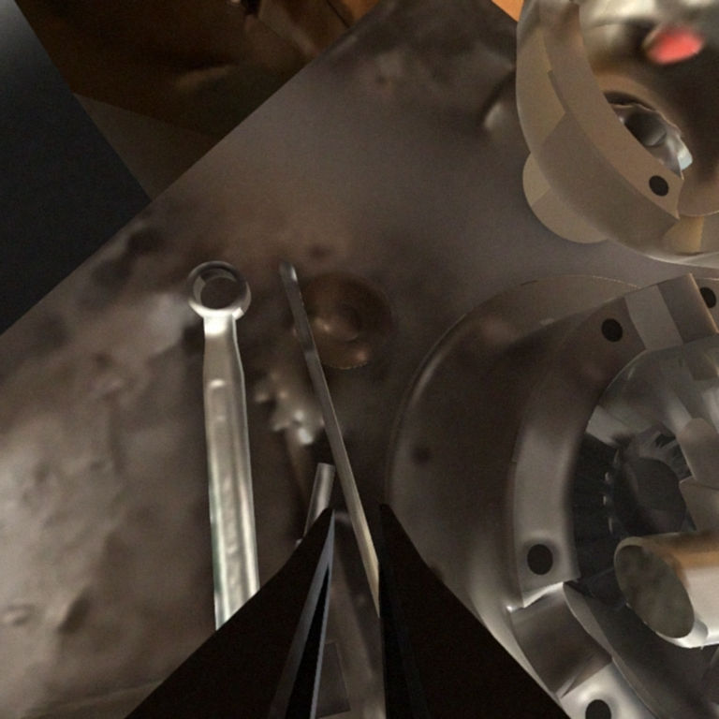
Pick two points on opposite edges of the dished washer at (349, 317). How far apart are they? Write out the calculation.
True size ≈ 4.9 cm
Endpoints: (336, 272), (363, 364)
Size in the image = √((363 - 336)² + (364 - 272)²) = 96 px
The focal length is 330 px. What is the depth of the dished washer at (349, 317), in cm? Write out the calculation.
Distance = focal length · true size / size in the image = 330 · 4.9 / 96 = 16.8 cm
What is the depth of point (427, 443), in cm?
14.2
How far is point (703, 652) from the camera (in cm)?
12.1
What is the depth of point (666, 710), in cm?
10.3
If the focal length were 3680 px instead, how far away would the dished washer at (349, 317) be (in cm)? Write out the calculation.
Distance = focal length · true size / size in the image = 3680 · 4.9 / 96 = 187.8 cm
